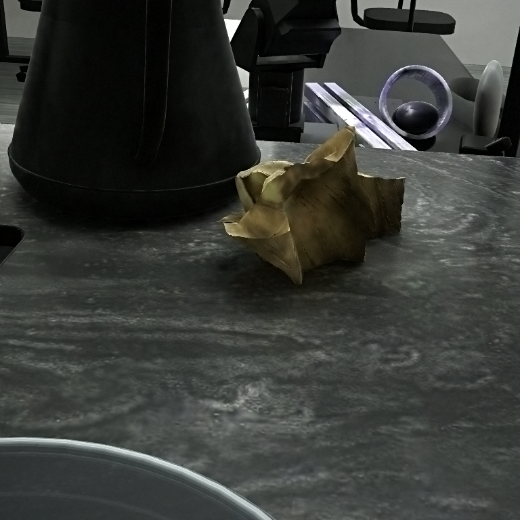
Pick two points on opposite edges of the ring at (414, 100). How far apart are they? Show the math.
Actual span ≈ 8.7 cm
Edge pixels: (388, 79), (444, 125)
Span in pixels = √((444 − 388)² + (125 − 79)²) = 72 px
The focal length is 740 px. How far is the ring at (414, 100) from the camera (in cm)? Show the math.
Distance = focal length × actual span / span in pixels = 740 × 8.7 / 72 = 89.4 cm
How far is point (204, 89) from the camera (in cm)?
40.2
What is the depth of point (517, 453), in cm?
25.0
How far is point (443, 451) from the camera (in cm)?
24.9
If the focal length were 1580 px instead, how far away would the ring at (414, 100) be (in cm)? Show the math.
Distance = focal length × actual span / span in pixels = 1580 × 8.7 / 72 = 190.9 cm
